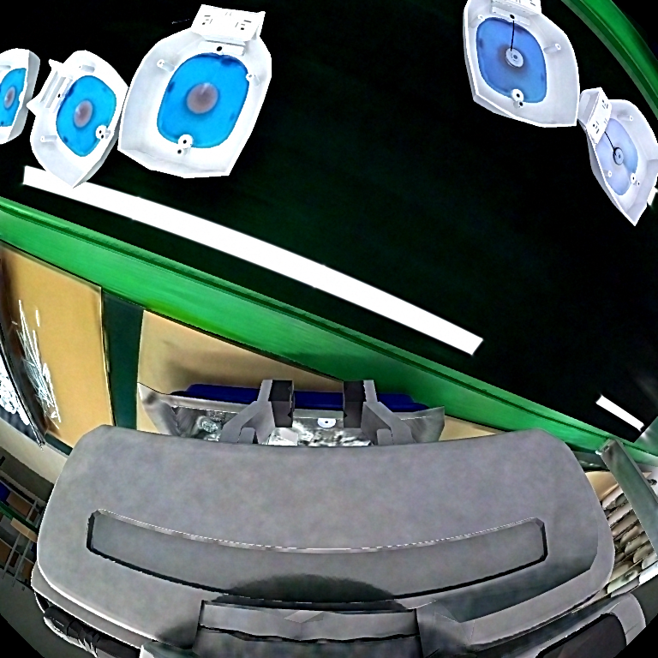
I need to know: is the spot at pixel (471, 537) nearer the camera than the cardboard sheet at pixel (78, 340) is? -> Yes.
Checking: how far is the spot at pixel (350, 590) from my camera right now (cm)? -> 5.6cm.
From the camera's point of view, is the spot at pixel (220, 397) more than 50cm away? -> No.
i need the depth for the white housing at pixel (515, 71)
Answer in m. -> 0.120m.
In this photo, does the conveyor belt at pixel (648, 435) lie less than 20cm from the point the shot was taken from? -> No.
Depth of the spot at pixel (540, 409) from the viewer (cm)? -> 28.6cm.
